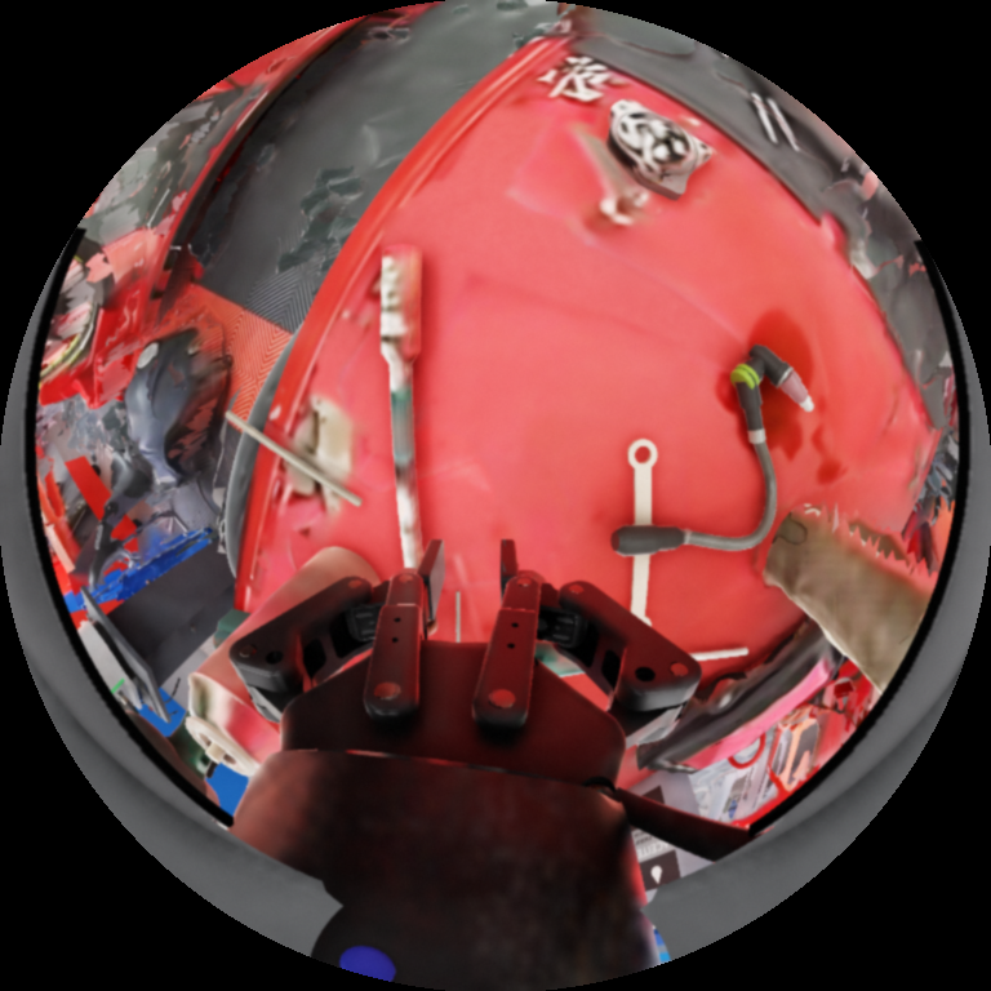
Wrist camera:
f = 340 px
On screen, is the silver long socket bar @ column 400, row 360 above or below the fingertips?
Above
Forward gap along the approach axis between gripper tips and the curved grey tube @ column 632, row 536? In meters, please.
0.021 meters
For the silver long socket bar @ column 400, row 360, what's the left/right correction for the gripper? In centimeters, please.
4.0 centimeters left
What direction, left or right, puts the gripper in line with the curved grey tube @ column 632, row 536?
Right
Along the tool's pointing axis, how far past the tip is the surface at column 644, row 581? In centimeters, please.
4.0 centimeters
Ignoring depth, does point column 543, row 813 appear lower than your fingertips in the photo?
Yes
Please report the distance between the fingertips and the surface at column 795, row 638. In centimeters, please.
31.2 centimeters
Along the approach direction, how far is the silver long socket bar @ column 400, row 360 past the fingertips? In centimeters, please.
3.5 centimeters
